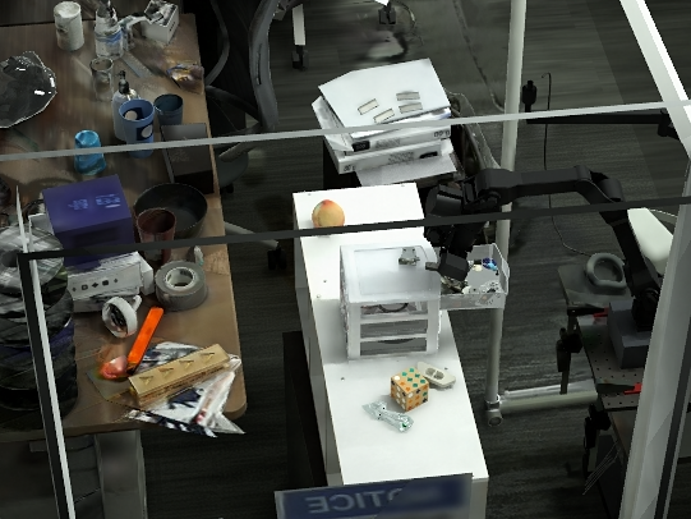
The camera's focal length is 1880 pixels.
Looking through the camera, the spot at pixel (685, 345) is about 263 centimetres away.
Looking through the camera, the white box at (130, 275) is about 418 centimetres away.
Looking through the camera, the crumpled printed packaging at (179, 412) is about 403 centimetres away.
